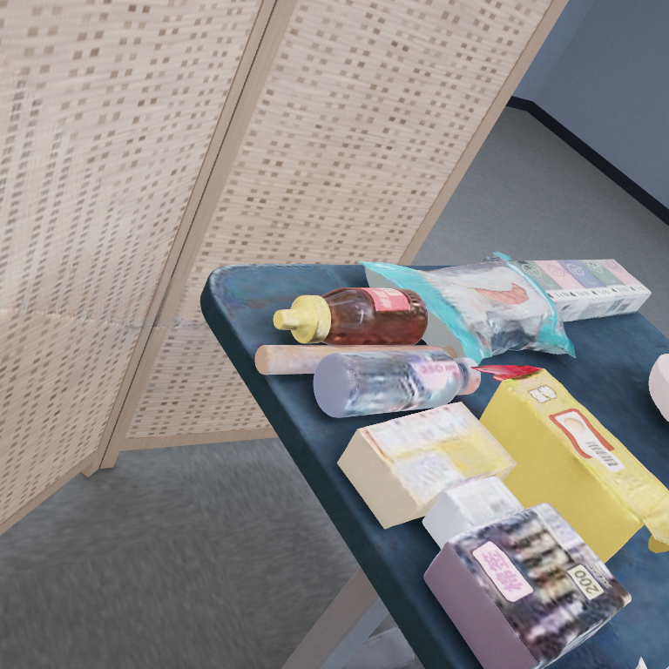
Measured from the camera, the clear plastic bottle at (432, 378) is 0.627 metres away.
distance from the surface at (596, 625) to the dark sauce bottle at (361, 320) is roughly 0.301 metres
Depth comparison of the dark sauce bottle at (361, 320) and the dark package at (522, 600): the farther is the dark sauce bottle.
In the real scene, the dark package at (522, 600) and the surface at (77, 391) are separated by 0.850 metres, point to point.
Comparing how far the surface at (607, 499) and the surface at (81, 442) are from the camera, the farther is the surface at (81, 442).
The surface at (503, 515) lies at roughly 0.542 metres from the camera.
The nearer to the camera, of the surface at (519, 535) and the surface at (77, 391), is the surface at (519, 535).
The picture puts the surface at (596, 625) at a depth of 0.491 metres.
